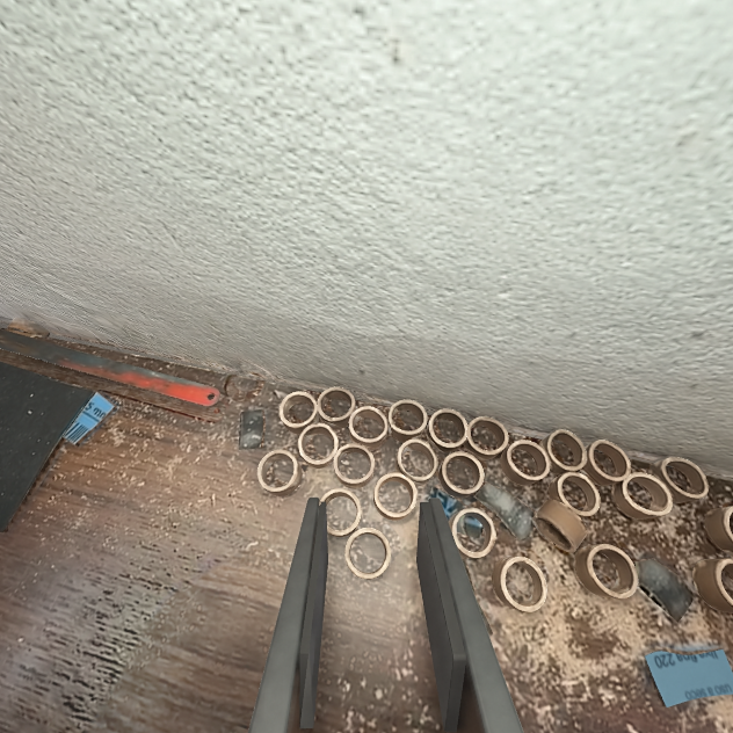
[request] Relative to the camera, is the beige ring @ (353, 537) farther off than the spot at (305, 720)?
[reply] Yes.
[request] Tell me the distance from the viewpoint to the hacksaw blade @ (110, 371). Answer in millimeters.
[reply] Approximately 223 mm.
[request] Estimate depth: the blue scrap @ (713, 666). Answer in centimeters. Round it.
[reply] Approximately 17 cm.
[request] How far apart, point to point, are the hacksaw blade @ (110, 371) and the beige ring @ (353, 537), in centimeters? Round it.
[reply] Approximately 17 cm.
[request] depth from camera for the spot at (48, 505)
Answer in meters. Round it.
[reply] Approximately 0.19 m.
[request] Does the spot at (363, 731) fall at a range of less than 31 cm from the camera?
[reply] Yes.
